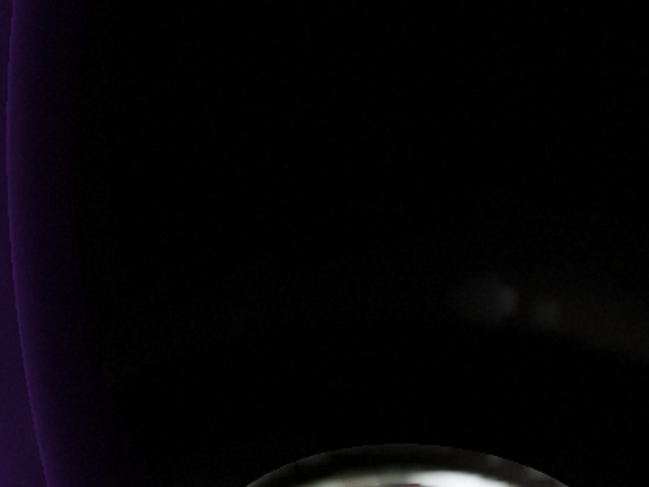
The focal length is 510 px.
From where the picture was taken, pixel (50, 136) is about 1.7 cm away.
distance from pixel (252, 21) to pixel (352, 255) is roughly 4.3 cm
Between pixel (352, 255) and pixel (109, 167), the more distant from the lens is pixel (352, 255).
